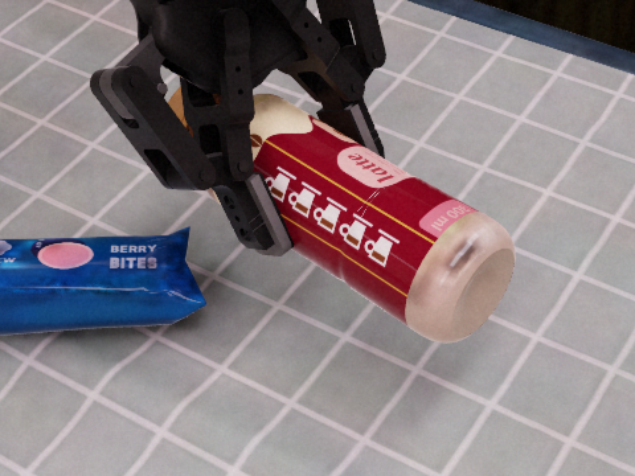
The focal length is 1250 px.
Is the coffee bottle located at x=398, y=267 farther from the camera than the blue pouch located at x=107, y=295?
No.
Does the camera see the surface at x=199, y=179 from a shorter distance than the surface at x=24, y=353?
Yes.
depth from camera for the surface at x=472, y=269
About 484 mm from the camera.
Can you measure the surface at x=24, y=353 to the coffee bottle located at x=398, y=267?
Looks like 193 mm.
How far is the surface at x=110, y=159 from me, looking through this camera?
Around 682 mm.
